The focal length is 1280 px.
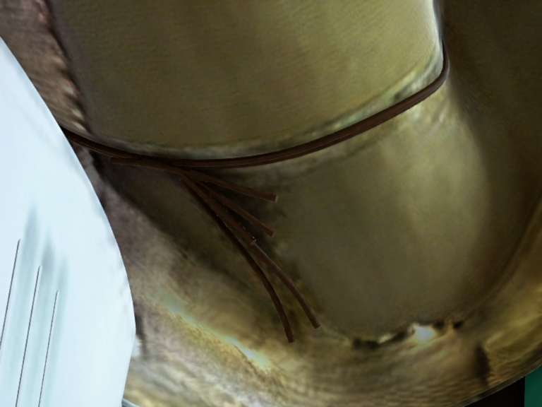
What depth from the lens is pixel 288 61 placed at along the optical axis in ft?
1.117

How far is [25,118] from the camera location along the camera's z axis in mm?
251

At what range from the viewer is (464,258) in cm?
38.3

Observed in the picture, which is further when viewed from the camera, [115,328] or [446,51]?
[446,51]

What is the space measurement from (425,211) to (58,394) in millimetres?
147

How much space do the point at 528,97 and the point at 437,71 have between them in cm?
5.3

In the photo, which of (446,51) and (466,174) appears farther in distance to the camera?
(446,51)

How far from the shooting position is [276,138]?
13.95 inches

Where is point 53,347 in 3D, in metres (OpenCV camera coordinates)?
(-0.044, 0.029, 0.261)

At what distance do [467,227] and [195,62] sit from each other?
100 millimetres

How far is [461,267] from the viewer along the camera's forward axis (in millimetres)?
383

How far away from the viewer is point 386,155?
1.204 feet

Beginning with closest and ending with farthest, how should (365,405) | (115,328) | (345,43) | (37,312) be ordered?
(37,312)
(115,328)
(345,43)
(365,405)

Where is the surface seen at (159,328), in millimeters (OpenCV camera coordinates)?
(-32, 36, 365)

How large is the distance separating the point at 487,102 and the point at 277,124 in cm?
8.9

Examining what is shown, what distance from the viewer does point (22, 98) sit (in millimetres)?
250

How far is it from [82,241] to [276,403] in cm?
10.1

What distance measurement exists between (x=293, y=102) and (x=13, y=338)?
13.1cm

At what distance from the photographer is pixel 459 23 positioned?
0.425 m

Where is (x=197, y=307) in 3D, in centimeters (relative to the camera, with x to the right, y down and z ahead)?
(-2.2, 3.1, 38.2)

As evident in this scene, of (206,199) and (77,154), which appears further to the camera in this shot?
(77,154)

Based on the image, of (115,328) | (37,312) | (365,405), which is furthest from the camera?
(365,405)

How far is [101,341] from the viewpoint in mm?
297
